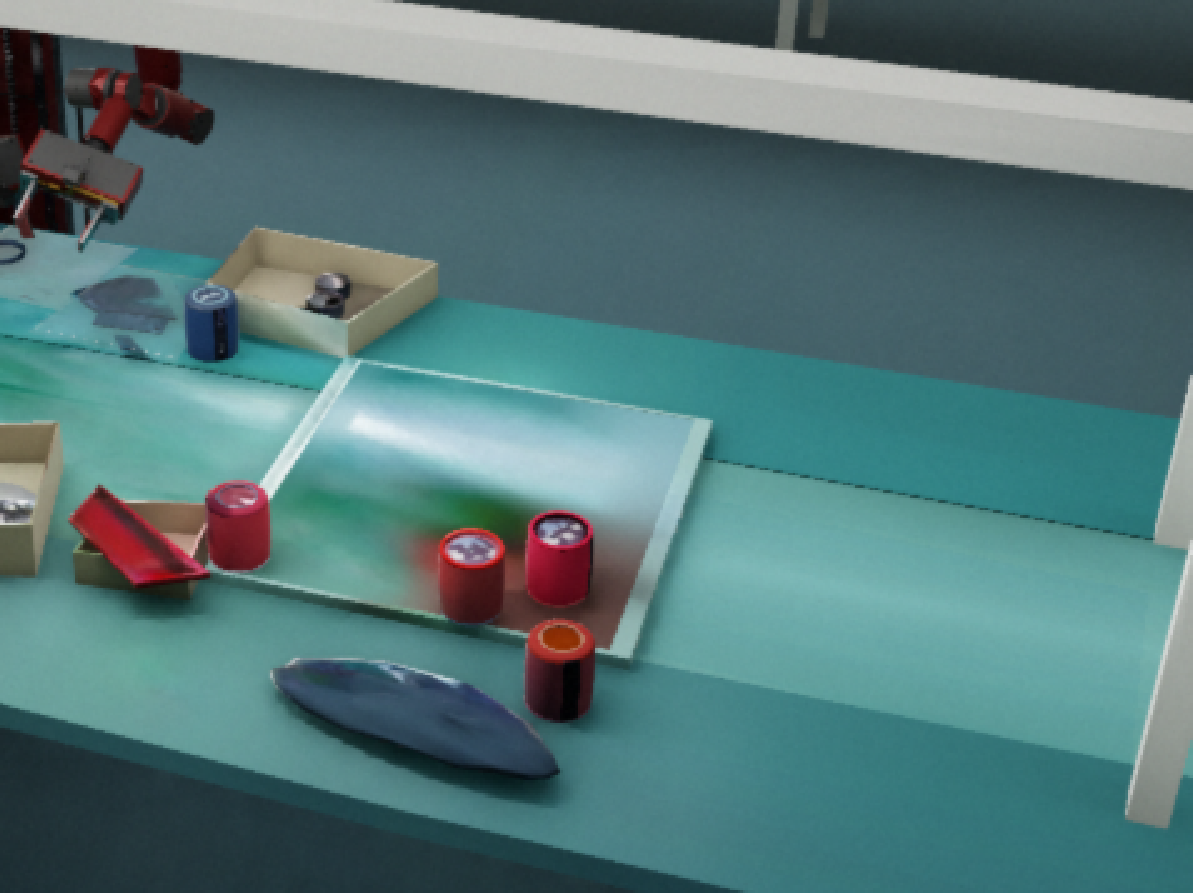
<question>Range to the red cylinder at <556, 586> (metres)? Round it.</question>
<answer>Somewhere near 2.4 metres.</answer>
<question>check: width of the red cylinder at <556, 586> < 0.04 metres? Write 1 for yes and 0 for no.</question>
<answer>0</answer>
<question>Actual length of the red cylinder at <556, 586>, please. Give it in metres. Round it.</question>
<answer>My estimate is 0.1 metres.</answer>
